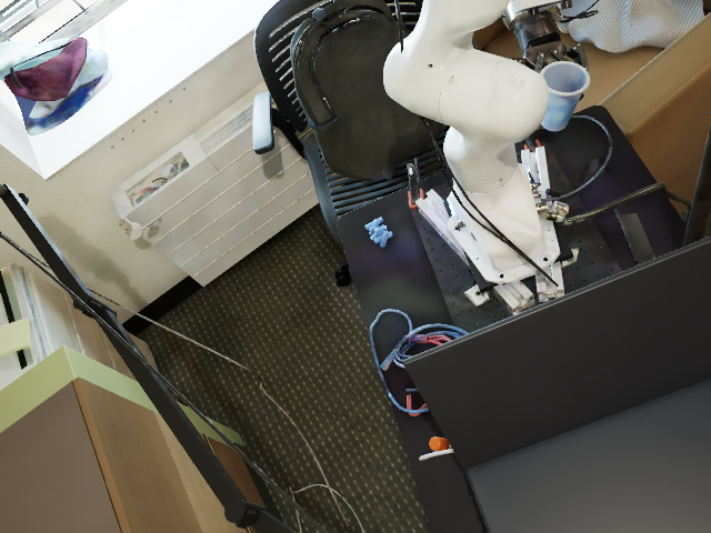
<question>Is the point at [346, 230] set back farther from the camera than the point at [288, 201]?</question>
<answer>no</answer>
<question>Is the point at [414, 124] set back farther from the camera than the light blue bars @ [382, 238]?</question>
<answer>yes</answer>
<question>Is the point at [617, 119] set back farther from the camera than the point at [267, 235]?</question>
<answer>no</answer>
